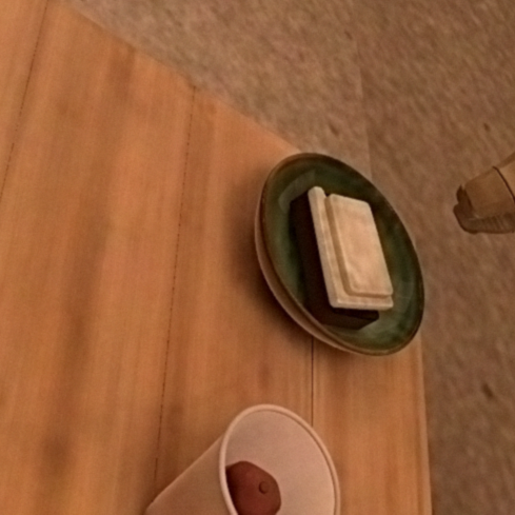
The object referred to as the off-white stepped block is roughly 10.7 cm long.
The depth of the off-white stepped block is 97.3 cm.
